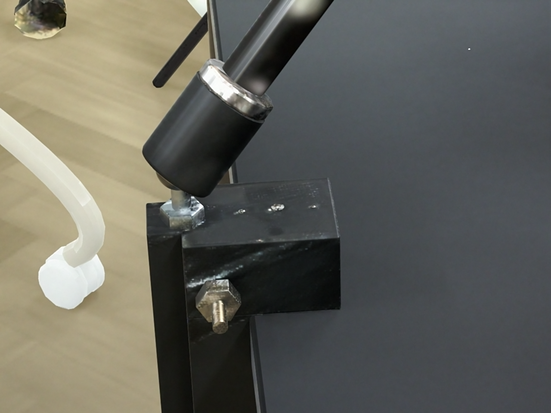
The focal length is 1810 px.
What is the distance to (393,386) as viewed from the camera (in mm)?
695

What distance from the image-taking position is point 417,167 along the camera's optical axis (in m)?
0.827

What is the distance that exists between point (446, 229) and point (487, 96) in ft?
0.391

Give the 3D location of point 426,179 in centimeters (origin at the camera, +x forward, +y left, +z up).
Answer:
(81.9, -6.8, 1.2)

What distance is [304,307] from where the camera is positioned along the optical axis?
0.735 metres

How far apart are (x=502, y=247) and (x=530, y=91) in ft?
0.449

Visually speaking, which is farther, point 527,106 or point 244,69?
point 527,106

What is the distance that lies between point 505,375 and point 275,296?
0.099m

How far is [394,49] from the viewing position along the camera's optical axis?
3.029ft

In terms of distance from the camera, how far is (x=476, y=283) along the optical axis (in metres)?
0.750

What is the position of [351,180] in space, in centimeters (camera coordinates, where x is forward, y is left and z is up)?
(82.0, -3.4, 1.2)

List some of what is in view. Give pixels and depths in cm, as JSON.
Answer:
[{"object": "black articulated arm stand", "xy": [215, 242], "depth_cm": 71.7}]

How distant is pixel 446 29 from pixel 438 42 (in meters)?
0.015

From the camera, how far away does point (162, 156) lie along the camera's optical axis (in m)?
0.704

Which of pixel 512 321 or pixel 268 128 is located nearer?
pixel 512 321

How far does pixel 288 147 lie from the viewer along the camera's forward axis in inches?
33.29

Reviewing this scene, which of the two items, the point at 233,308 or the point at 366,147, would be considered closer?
the point at 233,308

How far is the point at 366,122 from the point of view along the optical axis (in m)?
0.863
